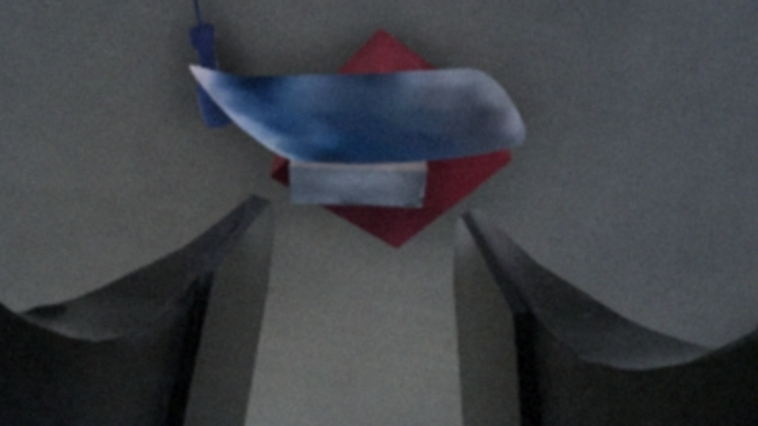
How far forward, along the gripper's axis, is the silver block from the tips of the jaws? Report lengths in mm. Answer in JSON.
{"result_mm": 5}
State the lateral offset of the silver block with respect to the gripper tips. Report lengths in mm. Answer in JSON. Positive means right.
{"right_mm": -4}
